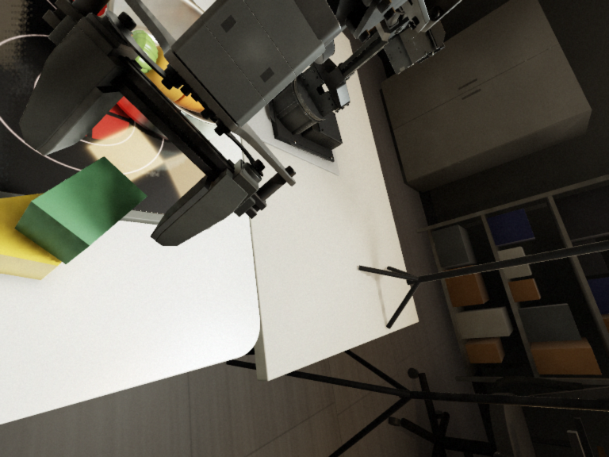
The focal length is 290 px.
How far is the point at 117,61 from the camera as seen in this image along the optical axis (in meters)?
0.100

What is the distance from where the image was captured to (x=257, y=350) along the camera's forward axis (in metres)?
0.433

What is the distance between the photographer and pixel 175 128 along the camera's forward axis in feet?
0.390

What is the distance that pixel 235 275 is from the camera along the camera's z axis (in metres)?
0.273

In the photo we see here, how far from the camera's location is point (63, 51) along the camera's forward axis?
93mm

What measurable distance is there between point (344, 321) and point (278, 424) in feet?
1.827

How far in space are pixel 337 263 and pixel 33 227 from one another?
551mm

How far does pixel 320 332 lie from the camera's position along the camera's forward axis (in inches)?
20.86

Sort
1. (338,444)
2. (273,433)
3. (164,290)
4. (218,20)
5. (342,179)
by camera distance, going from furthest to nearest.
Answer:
(338,444)
(273,433)
(342,179)
(164,290)
(218,20)

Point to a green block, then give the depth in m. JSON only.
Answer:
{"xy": [93, 190], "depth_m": 0.133}

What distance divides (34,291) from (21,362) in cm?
3.7

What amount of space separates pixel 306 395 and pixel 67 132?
1.130 meters

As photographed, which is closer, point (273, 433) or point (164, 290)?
point (164, 290)

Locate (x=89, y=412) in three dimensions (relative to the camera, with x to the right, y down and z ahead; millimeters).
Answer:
(-434, 371, 584)

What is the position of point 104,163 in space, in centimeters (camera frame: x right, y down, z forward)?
(-9.7, -3.1, 14.0)

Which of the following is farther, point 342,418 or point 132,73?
point 342,418

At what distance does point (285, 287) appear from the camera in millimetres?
493

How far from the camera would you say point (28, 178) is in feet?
0.569
